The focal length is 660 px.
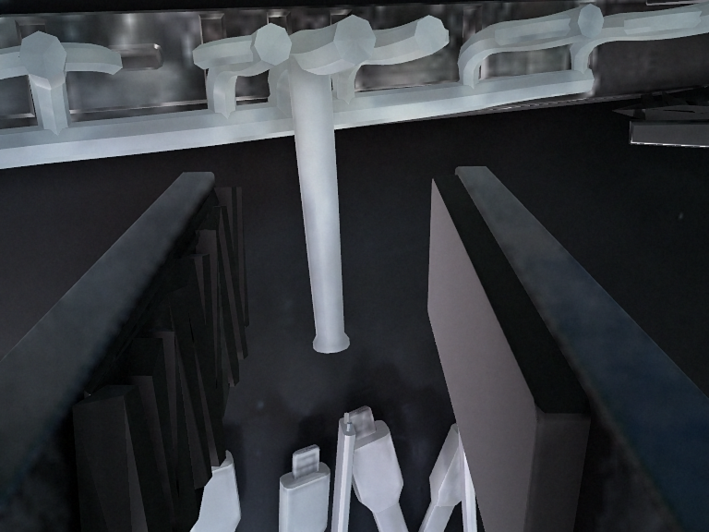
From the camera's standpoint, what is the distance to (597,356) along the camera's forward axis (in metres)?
0.04

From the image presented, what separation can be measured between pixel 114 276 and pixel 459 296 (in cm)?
3.1

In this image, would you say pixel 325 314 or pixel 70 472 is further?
pixel 325 314

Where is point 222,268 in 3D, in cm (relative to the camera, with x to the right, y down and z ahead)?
(-1.4, 0.0, 6.9)

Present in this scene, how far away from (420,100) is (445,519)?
110 millimetres

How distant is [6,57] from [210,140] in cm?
3.3

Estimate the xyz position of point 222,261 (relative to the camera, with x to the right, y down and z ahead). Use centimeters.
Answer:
(-1.4, 0.0, 6.9)

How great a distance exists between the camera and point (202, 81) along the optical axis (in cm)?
9.2

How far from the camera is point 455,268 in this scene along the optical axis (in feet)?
0.21

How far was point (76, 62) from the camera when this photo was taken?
0.207 feet

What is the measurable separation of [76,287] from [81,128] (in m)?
0.04

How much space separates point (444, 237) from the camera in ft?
0.23

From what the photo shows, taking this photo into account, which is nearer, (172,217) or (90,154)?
(172,217)

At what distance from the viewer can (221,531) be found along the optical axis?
0.14m

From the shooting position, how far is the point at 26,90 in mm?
83

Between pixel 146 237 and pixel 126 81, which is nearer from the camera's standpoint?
pixel 146 237

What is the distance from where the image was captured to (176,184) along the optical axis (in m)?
0.08
